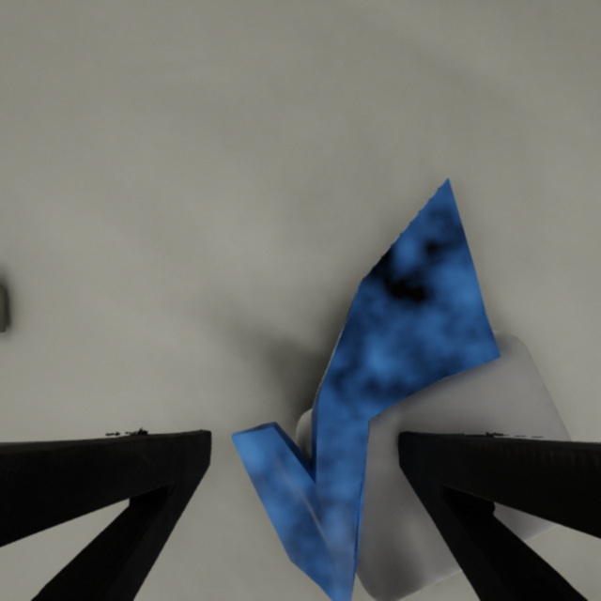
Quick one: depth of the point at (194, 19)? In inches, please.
5.5in.
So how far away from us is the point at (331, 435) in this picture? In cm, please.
10.3cm.
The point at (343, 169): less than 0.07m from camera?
No.
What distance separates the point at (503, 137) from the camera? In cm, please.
13.9cm.
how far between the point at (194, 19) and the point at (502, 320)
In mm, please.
194mm.
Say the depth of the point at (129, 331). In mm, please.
142mm.
